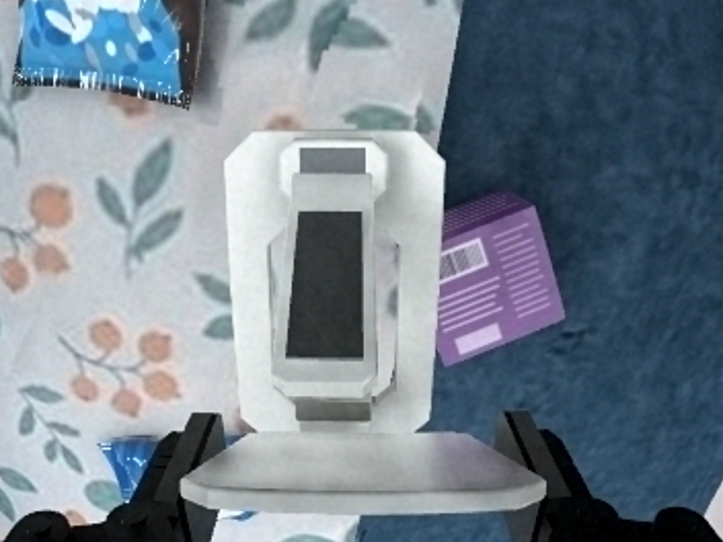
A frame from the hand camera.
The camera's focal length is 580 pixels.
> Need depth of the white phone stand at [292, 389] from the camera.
about 11.8 centimeters
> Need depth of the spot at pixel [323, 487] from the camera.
about 9.7 centimeters
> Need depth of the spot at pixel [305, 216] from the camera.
about 14.6 centimeters
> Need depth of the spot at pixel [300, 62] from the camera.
about 28.0 centimeters
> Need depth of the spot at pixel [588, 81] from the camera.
about 28.6 centimeters
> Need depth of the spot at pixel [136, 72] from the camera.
about 26.2 centimeters
